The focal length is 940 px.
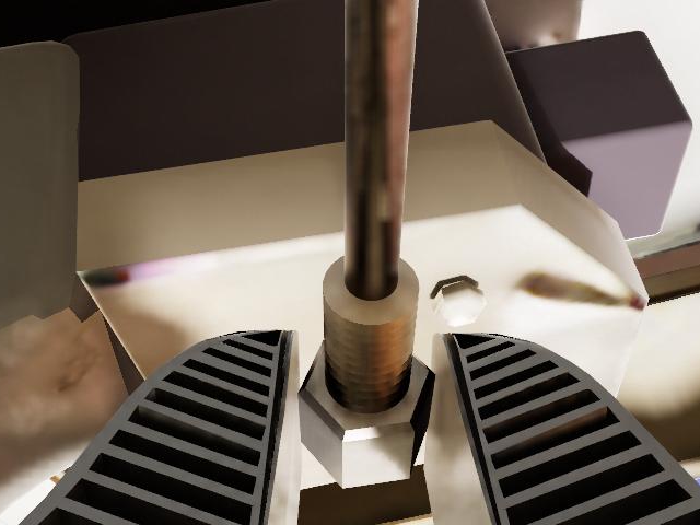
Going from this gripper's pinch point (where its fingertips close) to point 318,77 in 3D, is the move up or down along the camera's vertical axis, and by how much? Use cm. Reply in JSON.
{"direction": "up", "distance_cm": 5.5}

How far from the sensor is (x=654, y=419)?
31.7 cm

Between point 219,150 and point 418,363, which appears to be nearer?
point 418,363

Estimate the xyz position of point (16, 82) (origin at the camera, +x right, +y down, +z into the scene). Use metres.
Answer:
(-0.072, -0.039, 0.201)

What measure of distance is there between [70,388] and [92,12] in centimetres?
8.7

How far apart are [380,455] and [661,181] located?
126mm

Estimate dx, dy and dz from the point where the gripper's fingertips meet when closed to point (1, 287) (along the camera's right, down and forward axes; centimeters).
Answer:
(-6.5, -1.1, 5.4)

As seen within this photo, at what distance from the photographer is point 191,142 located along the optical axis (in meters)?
0.190

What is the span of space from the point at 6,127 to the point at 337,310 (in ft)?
0.417

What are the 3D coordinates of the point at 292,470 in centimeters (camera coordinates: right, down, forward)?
(-0.6, 2.3, 10.5)

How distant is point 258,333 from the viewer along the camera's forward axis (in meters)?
0.104

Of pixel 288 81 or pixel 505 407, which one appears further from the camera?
pixel 288 81

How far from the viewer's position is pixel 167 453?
8.9 cm

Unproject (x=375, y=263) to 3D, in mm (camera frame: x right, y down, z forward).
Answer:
(2, 0, 88)

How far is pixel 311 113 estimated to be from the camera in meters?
0.192

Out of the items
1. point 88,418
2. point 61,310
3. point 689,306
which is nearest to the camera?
point 61,310

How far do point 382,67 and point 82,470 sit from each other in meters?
0.046

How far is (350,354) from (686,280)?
28.3 cm

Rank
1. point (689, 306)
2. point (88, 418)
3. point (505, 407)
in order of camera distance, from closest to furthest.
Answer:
point (505, 407) < point (88, 418) < point (689, 306)

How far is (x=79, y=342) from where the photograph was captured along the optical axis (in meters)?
0.175

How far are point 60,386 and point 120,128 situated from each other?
54 millimetres

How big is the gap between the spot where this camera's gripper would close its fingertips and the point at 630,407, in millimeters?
230

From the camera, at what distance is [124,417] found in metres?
0.092

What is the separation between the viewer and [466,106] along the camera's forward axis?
0.190 m

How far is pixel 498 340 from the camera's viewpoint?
10.3cm

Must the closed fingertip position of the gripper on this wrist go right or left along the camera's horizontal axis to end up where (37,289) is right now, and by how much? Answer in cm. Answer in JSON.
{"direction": "left", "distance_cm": 5.8}

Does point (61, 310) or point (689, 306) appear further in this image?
point (689, 306)
